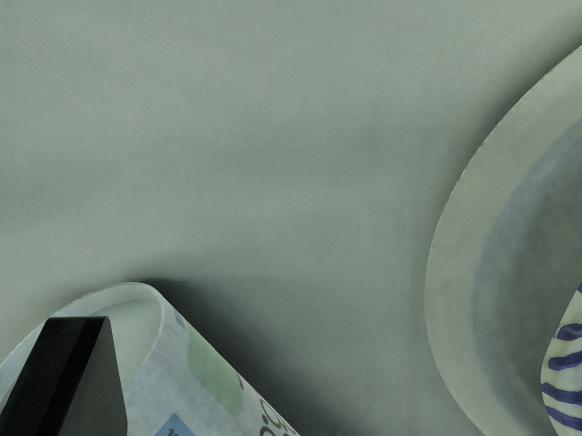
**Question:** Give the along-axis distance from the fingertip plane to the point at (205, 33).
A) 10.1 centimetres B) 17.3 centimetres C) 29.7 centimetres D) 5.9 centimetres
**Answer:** A

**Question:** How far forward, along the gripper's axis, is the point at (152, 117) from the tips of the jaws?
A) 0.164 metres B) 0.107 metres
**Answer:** B

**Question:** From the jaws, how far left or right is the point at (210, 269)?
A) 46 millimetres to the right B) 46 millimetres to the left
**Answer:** B

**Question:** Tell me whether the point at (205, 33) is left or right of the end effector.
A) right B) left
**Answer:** B

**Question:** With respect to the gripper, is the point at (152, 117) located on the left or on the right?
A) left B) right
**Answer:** A

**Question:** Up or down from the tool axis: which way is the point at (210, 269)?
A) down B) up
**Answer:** A

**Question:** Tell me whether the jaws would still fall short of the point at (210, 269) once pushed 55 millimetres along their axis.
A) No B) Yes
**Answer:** B

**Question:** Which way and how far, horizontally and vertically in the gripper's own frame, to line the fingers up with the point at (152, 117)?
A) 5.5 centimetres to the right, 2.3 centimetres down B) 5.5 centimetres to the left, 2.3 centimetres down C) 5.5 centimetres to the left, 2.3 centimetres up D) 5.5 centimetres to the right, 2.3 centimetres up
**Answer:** B

